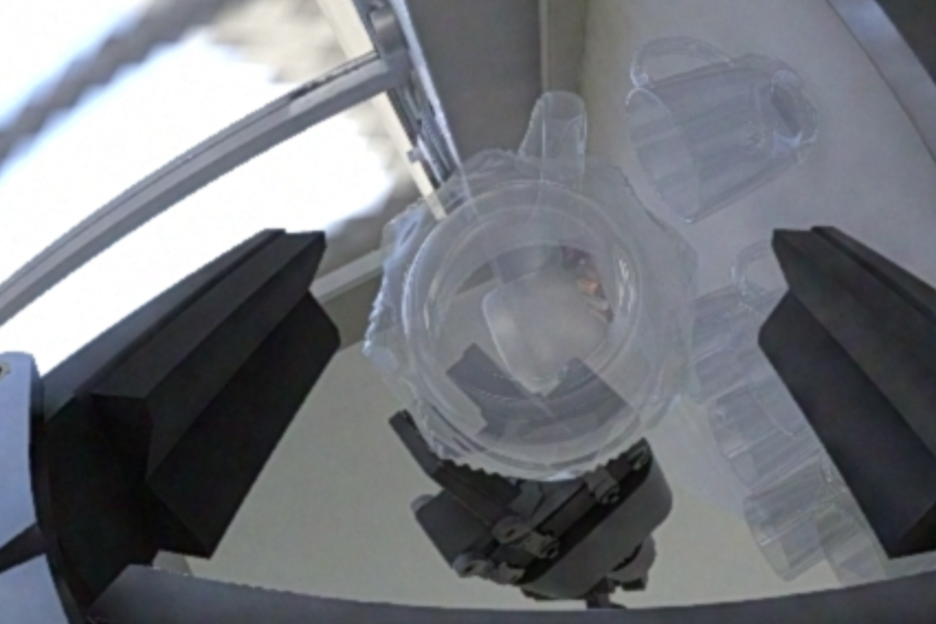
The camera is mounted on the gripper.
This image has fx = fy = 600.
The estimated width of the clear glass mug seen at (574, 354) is 2.4 in.
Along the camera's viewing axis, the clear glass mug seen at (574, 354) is 4.0 in out.
